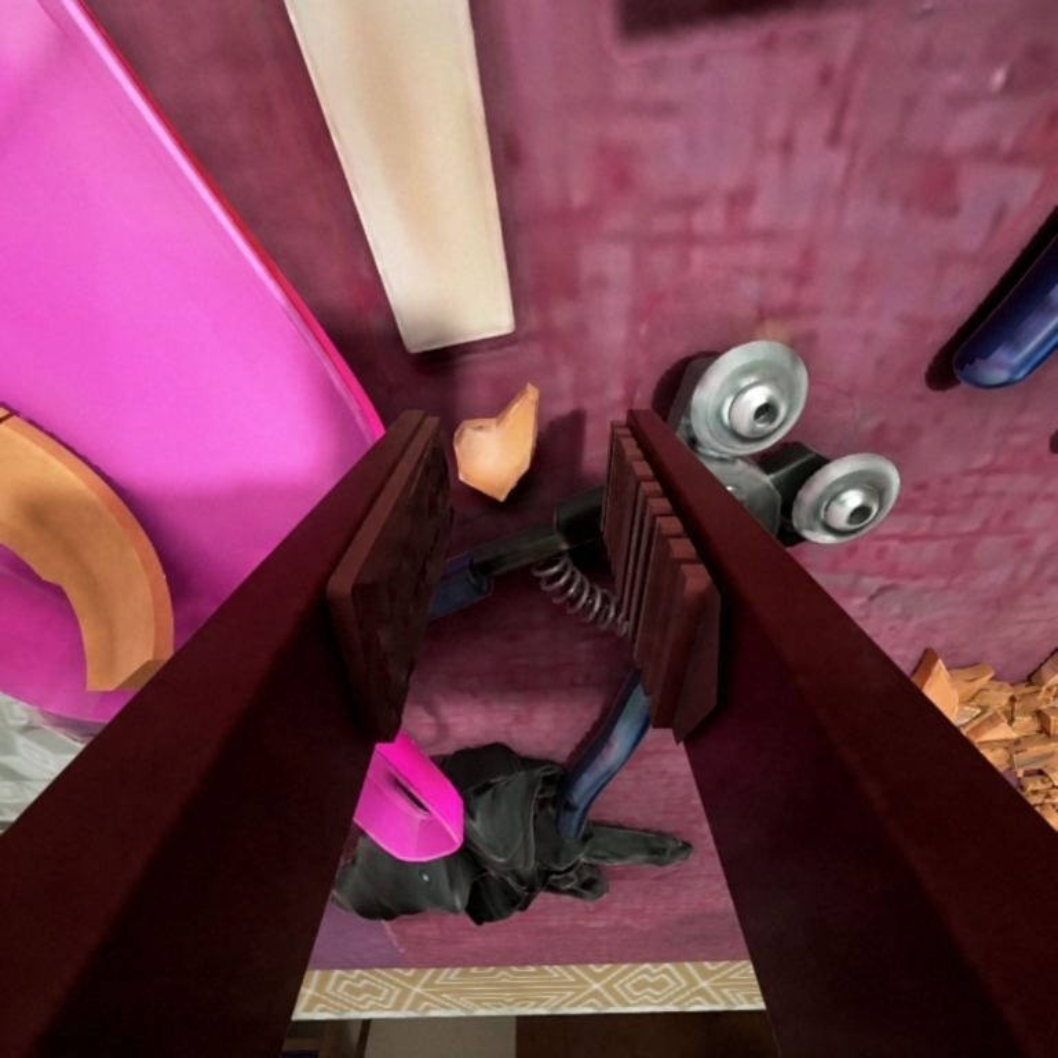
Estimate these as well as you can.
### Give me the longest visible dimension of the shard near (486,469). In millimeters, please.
27 millimeters.

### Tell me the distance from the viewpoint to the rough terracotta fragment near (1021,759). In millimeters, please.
165 millimeters.

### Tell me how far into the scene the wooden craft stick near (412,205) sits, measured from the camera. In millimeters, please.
80 millimeters.

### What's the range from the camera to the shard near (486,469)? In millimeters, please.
105 millimeters.

